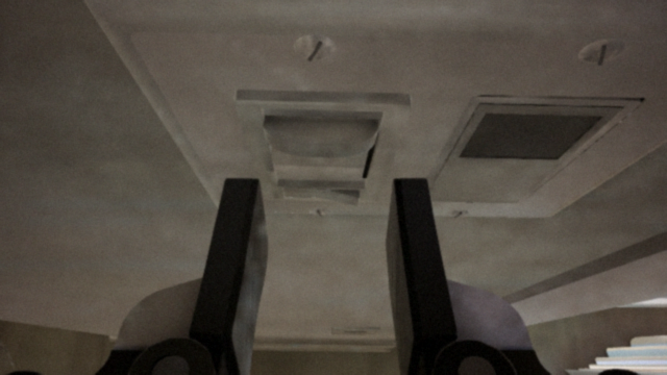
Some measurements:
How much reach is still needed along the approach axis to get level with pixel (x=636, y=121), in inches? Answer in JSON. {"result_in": 0.3}
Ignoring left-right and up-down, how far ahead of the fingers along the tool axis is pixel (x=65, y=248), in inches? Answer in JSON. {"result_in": 3.6}
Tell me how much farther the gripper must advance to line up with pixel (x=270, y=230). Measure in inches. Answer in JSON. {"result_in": 2.8}
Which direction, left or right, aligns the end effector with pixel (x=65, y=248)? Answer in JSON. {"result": "left"}
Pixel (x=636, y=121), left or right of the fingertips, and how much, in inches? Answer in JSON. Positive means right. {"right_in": 2.5}
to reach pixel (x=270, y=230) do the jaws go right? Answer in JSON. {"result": false}
